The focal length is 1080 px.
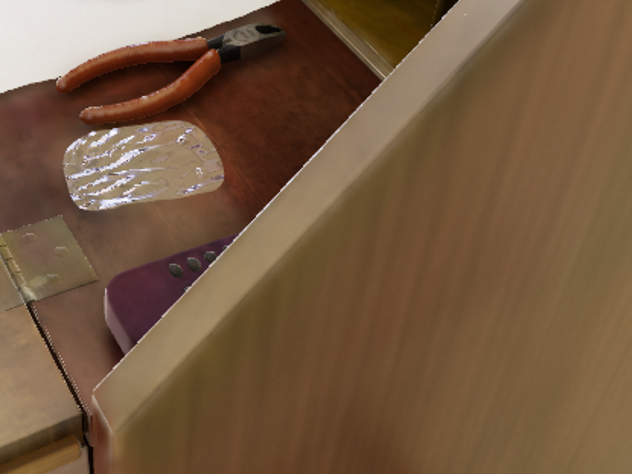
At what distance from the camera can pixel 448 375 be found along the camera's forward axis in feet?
1.614

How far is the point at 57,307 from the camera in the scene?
1.429 feet

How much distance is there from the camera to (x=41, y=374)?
41.2 centimetres

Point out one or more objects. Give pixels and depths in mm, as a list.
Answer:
- pliers [220,55]: 552 mm
- clear wrapper [95,176]: 487 mm

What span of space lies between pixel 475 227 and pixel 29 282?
7.14 inches

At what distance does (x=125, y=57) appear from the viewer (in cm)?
54.4

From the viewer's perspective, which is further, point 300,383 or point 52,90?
point 52,90

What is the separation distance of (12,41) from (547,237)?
0.948 feet

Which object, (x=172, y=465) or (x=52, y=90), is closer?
(x=172, y=465)

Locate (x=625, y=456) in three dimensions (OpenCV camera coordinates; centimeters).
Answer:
(20.0, 14.1, 71.7)

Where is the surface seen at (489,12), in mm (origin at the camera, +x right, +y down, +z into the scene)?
(56, -72, 347)

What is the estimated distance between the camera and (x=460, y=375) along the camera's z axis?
499 mm

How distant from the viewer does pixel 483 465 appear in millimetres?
589

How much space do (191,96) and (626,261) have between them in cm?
22.7

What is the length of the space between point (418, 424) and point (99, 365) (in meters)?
0.163

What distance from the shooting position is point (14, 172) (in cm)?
48.7

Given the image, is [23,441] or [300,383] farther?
[300,383]

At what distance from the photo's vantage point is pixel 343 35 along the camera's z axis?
59.3cm
